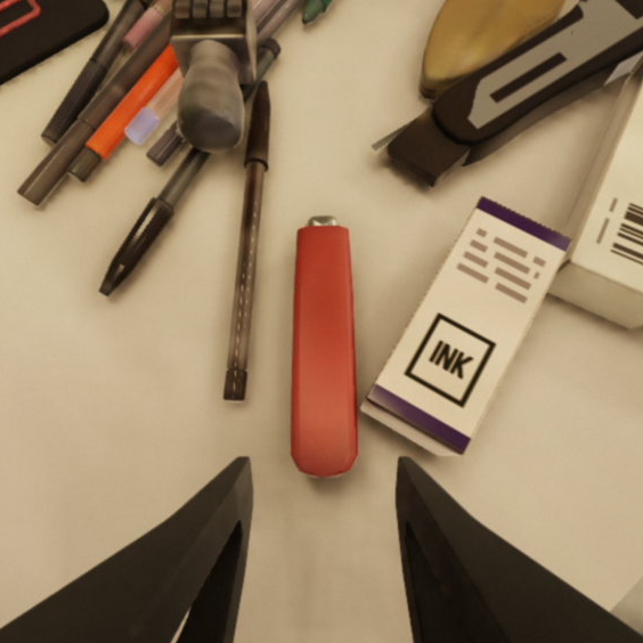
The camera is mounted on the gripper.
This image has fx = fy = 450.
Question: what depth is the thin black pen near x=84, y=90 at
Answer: 21.0 centimetres

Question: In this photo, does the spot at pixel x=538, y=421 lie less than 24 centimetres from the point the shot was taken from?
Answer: Yes

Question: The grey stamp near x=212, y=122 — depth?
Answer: 17.6 centimetres

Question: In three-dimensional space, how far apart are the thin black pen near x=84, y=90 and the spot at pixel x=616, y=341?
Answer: 25.2 centimetres

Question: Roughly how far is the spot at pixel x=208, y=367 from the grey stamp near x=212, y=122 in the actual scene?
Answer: 9.5 centimetres

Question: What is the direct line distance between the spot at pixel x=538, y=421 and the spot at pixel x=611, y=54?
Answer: 15.6 centimetres

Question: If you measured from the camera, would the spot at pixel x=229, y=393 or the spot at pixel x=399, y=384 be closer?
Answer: The spot at pixel x=399, y=384

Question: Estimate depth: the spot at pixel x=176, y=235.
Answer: 19.6 centimetres

